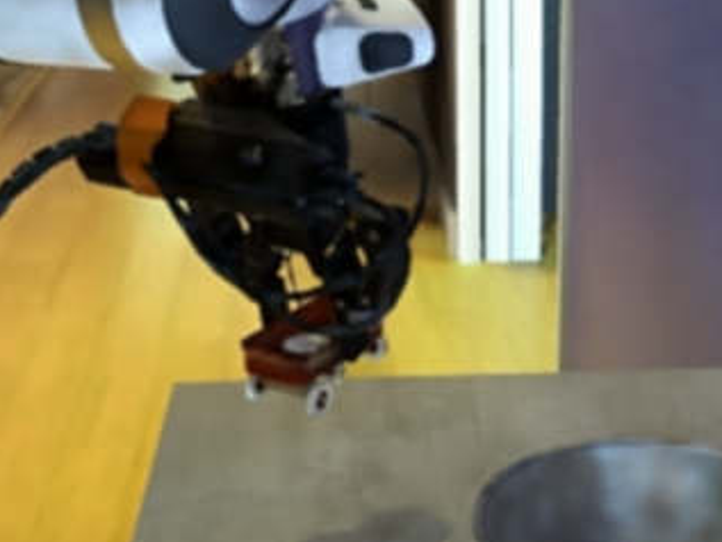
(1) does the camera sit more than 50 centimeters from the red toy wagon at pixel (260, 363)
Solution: yes
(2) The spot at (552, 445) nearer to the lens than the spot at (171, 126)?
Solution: no
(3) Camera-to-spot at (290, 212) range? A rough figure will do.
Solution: around 76 centimeters
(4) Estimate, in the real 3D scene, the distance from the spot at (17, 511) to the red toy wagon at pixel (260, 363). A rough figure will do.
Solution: around 183 centimeters
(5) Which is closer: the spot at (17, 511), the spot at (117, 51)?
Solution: the spot at (117, 51)
